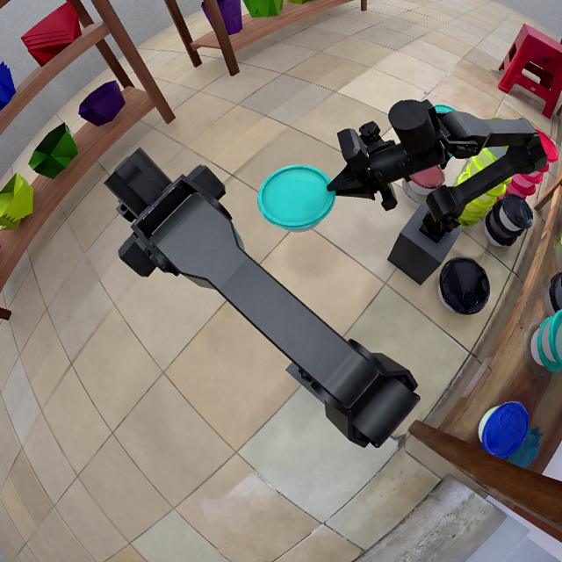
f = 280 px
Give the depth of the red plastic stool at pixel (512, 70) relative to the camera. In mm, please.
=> Maybe 920 mm.
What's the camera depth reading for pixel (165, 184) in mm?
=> It's about 269 mm away.
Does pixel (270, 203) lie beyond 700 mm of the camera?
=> no
